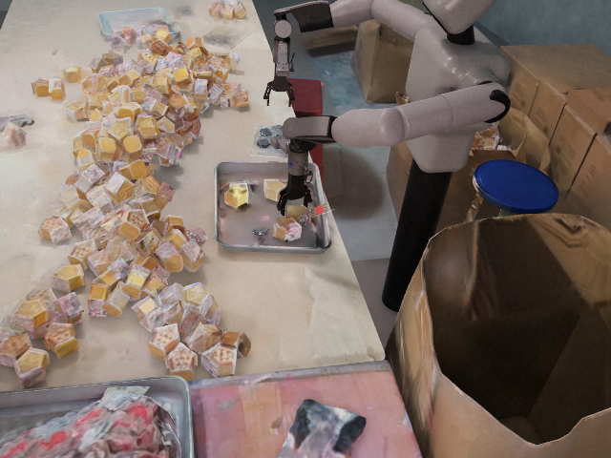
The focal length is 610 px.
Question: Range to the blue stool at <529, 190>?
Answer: approx. 2.36 m

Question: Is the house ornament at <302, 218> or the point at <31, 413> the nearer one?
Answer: the point at <31, 413>

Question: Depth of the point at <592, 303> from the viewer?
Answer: approx. 1.83 m

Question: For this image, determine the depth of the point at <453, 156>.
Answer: approx. 1.79 m

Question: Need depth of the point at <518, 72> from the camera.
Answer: approx. 2.92 m

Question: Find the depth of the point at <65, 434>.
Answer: approx. 1.18 m

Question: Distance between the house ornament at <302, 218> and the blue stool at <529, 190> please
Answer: approx. 1.03 m

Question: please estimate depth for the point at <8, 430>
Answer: approx. 1.24 m

